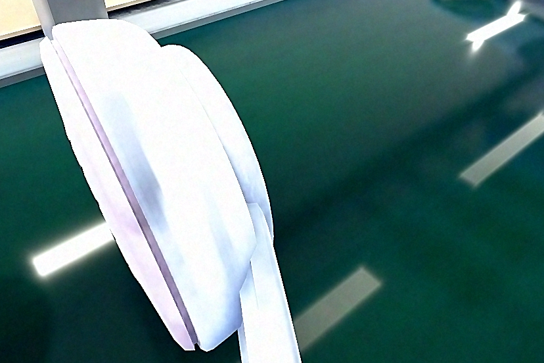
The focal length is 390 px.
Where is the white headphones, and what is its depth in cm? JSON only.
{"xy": [140, 158], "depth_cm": 7.0}
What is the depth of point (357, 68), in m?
0.273
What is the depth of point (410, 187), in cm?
19.2
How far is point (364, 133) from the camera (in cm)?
22.2
